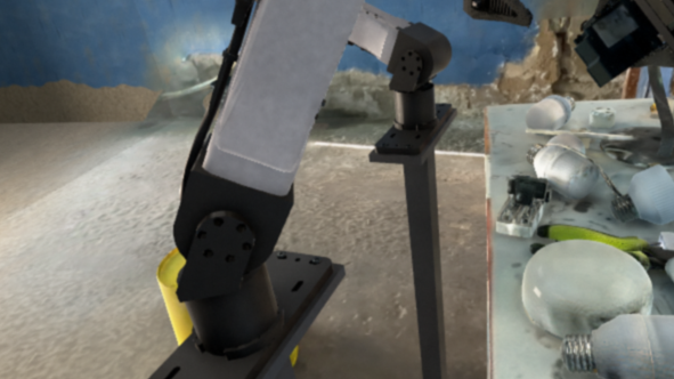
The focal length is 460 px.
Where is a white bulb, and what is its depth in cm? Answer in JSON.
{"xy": [549, 113], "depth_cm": 64.3}
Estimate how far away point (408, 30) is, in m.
0.64
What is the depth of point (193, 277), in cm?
28.9
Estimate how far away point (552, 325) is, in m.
0.34
